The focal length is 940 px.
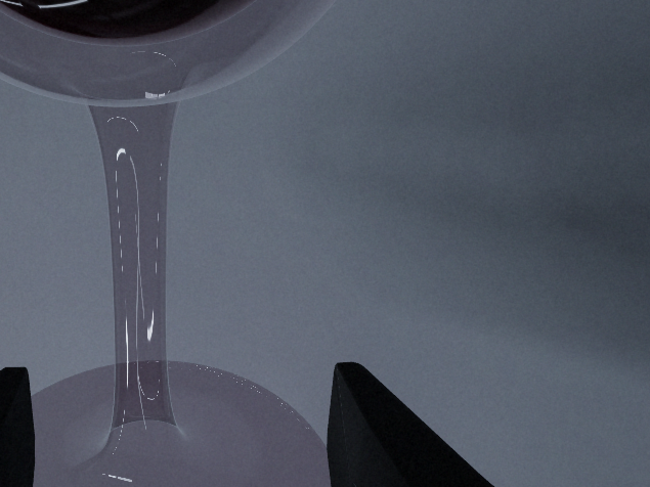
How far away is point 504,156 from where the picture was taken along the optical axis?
0.508 ft

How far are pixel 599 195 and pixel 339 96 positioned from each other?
44 millimetres

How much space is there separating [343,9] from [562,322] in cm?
6.5

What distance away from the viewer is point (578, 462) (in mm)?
184

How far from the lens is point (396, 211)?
0.168 metres

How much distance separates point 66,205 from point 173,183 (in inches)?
1.15

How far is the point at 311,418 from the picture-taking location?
0.666 ft

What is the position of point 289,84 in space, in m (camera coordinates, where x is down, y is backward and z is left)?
(-0.028, -0.161, 0.006)

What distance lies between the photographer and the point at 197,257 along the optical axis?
0.624 feet

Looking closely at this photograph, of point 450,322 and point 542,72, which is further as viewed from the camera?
point 450,322

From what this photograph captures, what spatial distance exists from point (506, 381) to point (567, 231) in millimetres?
35

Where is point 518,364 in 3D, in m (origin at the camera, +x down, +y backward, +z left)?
(0.021, -0.176, -0.034)

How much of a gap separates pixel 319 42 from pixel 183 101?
31 millimetres

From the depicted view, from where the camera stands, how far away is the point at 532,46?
0.471ft

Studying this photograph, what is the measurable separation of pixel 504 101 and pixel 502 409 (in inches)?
2.47

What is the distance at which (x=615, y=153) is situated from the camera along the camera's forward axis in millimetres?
148

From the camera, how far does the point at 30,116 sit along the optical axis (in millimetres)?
186

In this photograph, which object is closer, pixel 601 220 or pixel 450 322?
pixel 601 220

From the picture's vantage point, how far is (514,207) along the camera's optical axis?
0.523ft

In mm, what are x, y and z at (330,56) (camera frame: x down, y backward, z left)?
(-31, -156, -1)
